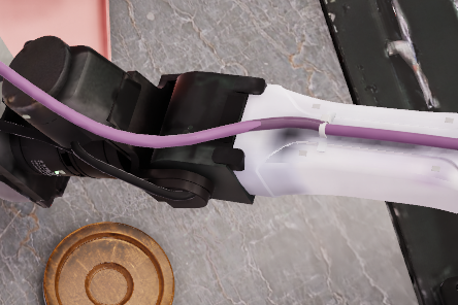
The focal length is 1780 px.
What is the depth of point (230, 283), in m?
1.503
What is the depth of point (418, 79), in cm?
156.4
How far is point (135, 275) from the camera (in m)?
1.493
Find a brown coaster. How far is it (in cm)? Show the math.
Position in the image: (113, 298)
Endpoints: (43, 286), (175, 286)
Size in pixels = 175 - 43 = 132 px
Real size ~ 11.0 cm
Depth = focal length * real size / size in pixels = 1780 * 11.0 / 132 = 148.3 cm
